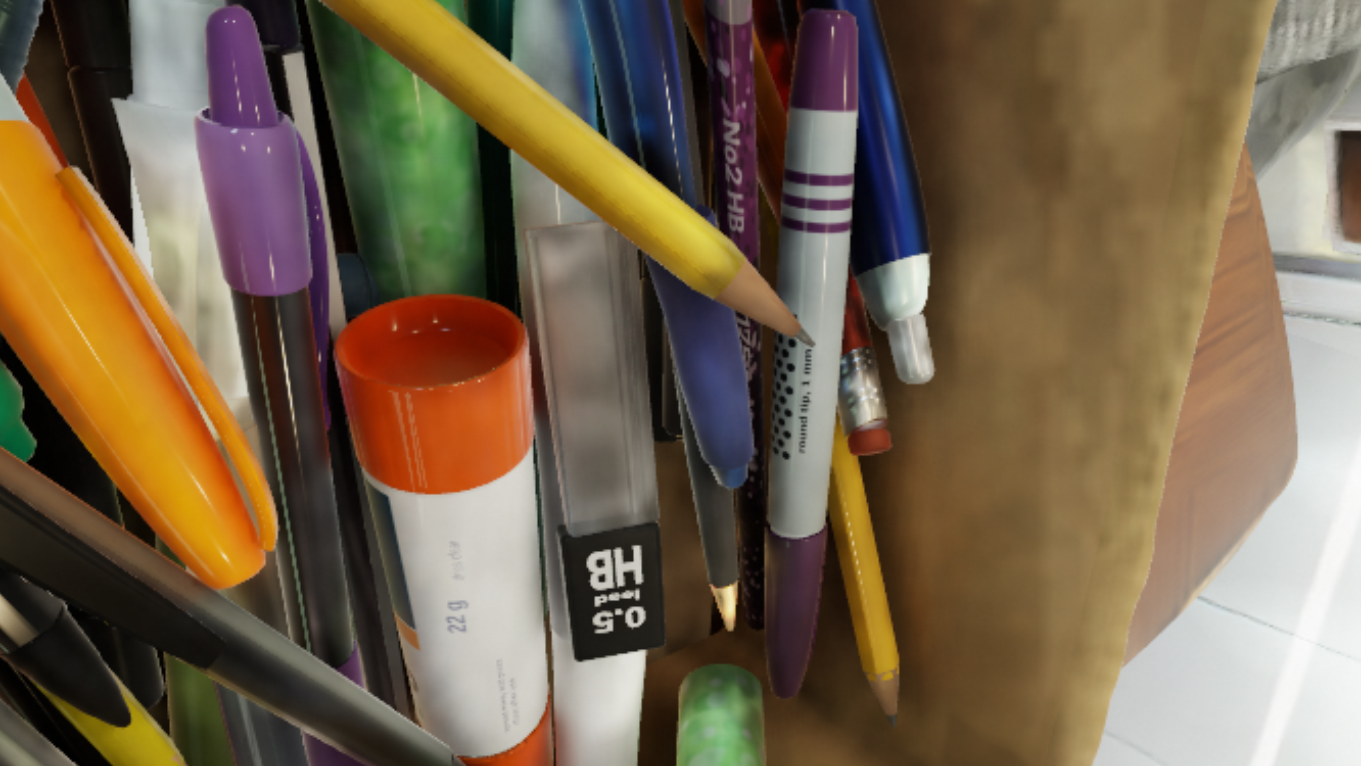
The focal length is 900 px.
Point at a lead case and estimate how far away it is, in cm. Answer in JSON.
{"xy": [603, 293], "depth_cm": 11.9}
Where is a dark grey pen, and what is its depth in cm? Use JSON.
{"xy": [58, 550], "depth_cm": 8.8}
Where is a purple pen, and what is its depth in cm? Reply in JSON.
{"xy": [240, 121], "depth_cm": 9.2}
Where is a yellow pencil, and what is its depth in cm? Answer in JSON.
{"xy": [581, 152], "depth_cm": 10.0}
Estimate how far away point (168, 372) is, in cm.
9.4
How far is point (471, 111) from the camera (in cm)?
9.9
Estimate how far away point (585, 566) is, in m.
0.138
